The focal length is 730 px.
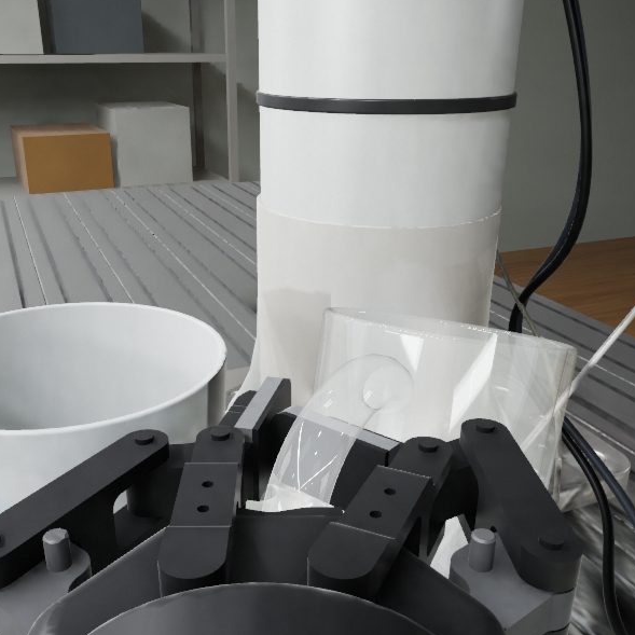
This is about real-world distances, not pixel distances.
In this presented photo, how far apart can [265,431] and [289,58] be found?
211 mm

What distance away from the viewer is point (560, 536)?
5.63 inches

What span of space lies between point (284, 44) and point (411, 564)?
27.2 cm

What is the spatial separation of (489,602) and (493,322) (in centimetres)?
56.8

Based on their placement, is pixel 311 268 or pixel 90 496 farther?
pixel 311 268

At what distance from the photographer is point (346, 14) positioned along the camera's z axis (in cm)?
32.2

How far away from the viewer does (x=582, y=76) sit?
1.216 ft

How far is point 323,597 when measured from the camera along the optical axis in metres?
0.092

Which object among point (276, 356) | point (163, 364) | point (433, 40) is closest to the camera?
point (433, 40)

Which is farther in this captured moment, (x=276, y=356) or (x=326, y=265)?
(x=276, y=356)

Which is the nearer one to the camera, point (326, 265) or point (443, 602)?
point (443, 602)

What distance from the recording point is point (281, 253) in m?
0.376

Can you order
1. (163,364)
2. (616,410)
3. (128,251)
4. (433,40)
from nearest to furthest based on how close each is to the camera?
(433,40), (163,364), (616,410), (128,251)

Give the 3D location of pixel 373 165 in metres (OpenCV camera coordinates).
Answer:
(0.026, -0.070, 0.341)

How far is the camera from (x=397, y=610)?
126 mm

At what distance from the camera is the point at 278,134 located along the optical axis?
1.186 ft

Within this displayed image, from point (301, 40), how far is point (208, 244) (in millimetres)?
613

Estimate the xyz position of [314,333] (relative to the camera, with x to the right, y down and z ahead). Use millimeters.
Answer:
(-2, 8, 376)

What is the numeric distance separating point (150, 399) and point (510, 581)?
253 millimetres

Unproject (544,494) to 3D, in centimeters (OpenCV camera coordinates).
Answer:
(5.0, 3.9, 16.0)

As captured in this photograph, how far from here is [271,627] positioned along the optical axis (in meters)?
0.085

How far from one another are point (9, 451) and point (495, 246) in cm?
26.8

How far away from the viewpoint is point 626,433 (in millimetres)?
491
